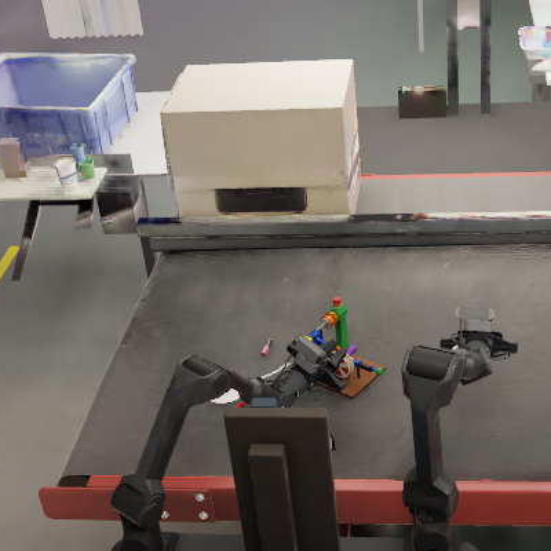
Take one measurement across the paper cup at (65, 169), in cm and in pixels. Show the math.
True span ~ 11.2 cm
Opposite edges: (64, 158), (67, 191)
Span in pixels = sqrt((67 - 64)**2 + (191 - 158)**2) = 33 px
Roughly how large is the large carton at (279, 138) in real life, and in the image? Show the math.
True span ~ 56.2 cm
Opposite edges: (164, 143), (357, 136)
Span in pixels = sqrt((357 - 164)**2 + (143 - 136)**2) = 193 px
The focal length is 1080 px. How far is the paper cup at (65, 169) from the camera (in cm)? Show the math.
Distance = focal length * true span / span in pixels = 1080 * 11.2 / 33 = 366.5 cm
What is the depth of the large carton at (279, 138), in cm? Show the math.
Distance = focal length * true span / span in pixels = 1080 * 56.2 / 193 = 314.5 cm
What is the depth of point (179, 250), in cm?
313.9
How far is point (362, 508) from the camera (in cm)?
229.9
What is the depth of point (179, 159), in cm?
303.9
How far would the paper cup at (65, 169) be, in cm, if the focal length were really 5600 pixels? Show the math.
Distance = focal length * true span / span in pixels = 5600 * 11.2 / 33 = 1900.6 cm
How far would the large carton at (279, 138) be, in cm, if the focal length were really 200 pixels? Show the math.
Distance = focal length * true span / span in pixels = 200 * 56.2 / 193 = 58.2 cm
